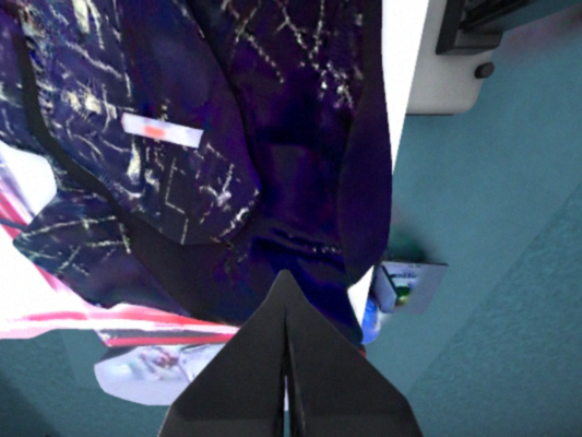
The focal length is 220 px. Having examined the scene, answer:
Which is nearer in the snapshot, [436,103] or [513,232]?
[436,103]

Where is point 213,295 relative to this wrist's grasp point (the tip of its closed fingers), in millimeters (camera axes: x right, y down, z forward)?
(-94, 64, 156)

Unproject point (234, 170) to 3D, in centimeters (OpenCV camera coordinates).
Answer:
(-5.0, -4.2, 19.0)

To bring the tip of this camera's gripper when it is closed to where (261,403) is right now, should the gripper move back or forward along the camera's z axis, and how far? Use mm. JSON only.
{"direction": "back", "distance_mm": 75}

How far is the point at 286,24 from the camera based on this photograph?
16.1 centimetres

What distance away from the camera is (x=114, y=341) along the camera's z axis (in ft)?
1.072

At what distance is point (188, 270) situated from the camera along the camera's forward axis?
0.812 feet

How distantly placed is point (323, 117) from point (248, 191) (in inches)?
3.72

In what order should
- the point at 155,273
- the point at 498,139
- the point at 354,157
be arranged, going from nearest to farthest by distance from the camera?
the point at 354,157, the point at 155,273, the point at 498,139

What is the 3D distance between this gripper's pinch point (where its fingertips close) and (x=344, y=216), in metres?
0.142

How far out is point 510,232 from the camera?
3.869 ft

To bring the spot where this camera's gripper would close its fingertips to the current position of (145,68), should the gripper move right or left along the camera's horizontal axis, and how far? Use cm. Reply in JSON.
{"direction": "left", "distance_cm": 10.3}

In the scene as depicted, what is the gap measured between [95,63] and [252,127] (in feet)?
0.384

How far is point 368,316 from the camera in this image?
1.187 meters

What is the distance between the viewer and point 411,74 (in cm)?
18.9

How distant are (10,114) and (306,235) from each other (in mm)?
285

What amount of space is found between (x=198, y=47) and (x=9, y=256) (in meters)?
0.331

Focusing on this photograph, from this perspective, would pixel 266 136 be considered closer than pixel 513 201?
Yes

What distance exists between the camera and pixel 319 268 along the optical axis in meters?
0.260

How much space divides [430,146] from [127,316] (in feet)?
3.840

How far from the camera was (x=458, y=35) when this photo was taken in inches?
22.81

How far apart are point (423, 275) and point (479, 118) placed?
2.618 feet

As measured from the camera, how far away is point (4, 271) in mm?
261

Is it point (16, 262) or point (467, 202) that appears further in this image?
point (467, 202)

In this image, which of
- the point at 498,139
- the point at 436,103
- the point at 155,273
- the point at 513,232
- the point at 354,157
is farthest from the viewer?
the point at 513,232

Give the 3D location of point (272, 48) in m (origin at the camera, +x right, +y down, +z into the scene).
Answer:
(-0.015, -0.131, 0.167)

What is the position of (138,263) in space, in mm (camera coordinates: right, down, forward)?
(-173, 51, 242)
